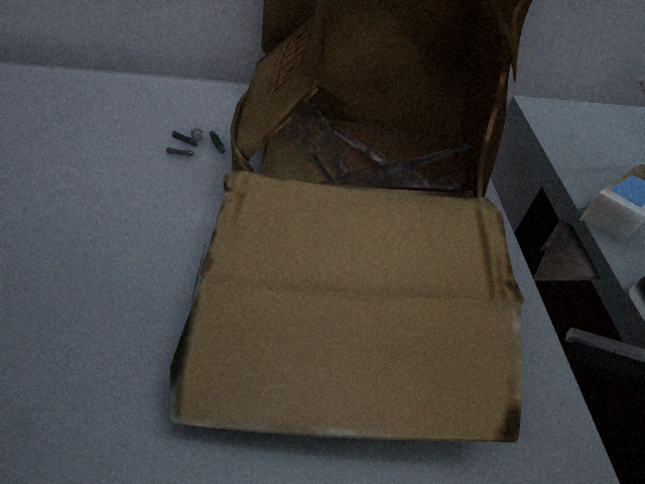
* **camera-nearest of point (625, 197) and point (430, 216):** point (430, 216)
* **distance point (433, 328) to point (619, 459):** 0.339 m
* **greater camera distance (point (469, 316), point (619, 459)):** point (619, 459)
* **point (337, 81) camera distance:** 0.401 m
* **direct distance point (430, 216)–point (325, 375):** 0.110 m
* **point (625, 197) to point (337, 81) dist:** 0.232 m
* **depth at point (325, 375):** 0.227 m
* **measured depth of point (433, 328):** 0.242 m
